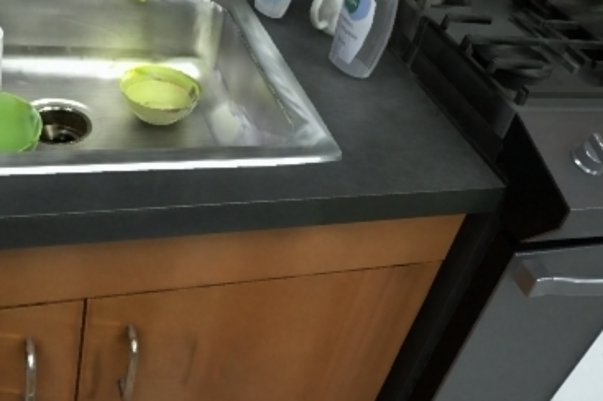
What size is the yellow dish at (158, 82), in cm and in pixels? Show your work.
Real size ≈ 11.0 cm
Edge pixels: (123, 95), (202, 95)
Size in pixels = 202 − 123 = 79 px
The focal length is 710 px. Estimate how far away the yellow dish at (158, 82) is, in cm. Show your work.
Depth = focal length × real size ÷ size in pixels = 710 × 11.0 ÷ 79 = 98.9 cm
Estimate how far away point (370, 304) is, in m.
0.930
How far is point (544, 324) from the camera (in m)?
0.962
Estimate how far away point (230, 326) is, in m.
0.857
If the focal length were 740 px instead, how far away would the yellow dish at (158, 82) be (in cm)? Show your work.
Depth = focal length × real size ÷ size in pixels = 740 × 11.0 ÷ 79 = 103.0 cm
